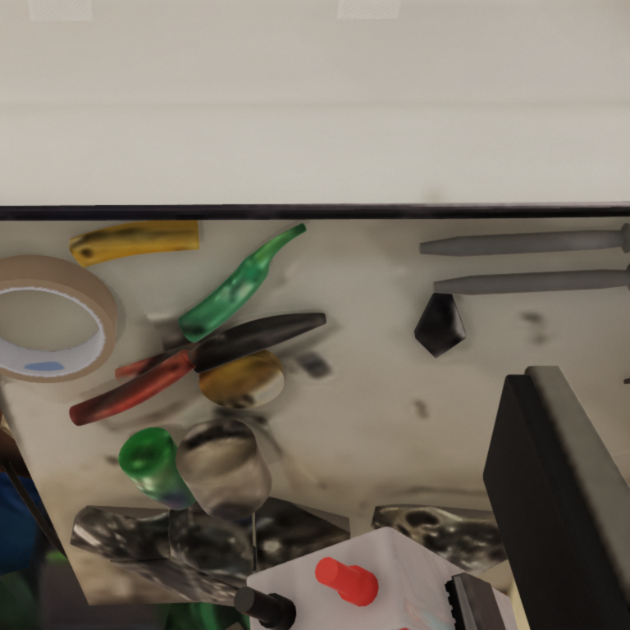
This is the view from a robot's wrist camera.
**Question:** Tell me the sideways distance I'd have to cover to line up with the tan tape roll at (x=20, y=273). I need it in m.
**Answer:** 0.104 meters to the left to line up with the tan tape roll.

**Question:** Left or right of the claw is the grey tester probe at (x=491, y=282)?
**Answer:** That's right.

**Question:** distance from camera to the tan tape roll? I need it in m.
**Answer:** Looks like 0.513 meters.

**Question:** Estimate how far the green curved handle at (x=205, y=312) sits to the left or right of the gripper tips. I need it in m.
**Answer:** About 0.006 meters to the left.

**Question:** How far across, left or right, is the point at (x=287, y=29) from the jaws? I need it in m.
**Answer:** For the point at (x=287, y=29): 0.030 meters to the right.

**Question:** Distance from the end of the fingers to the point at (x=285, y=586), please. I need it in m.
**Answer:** My estimate: 0.183 meters.

